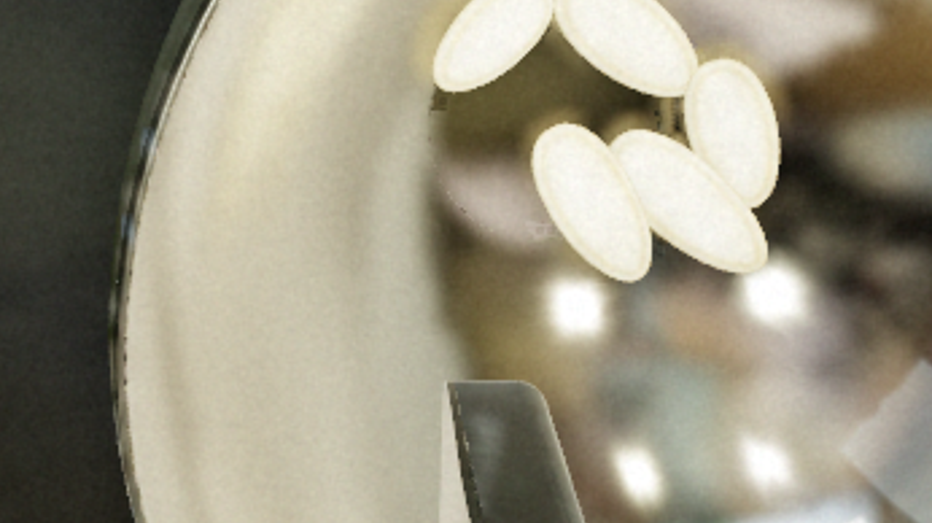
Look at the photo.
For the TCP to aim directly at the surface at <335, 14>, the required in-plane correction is 0.010 m to the right and 0.018 m up.
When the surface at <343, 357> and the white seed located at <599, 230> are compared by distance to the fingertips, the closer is the surface at <343, 357>.
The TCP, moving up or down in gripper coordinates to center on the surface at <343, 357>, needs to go 0.019 m down.
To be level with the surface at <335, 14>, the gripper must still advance 0.077 m.
